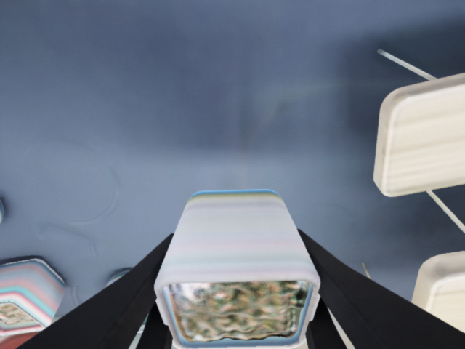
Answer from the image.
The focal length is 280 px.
After going 6.1 centimetres forward, am I still short of the light wooden tiered display shelf at (423, 147)? Answer yes or no.
no
Vertically, in the gripper's view, how far is the light wooden tiered display shelf at (423, 147) from the jaws' center line, in centimetres? Reply in plain English.
Looks like 3.0 centimetres up.
How far do I shift left or right to line up with the light wooden tiered display shelf at (423, 147), in centimetres? Reply in plain English.
Something like 8.5 centimetres right.
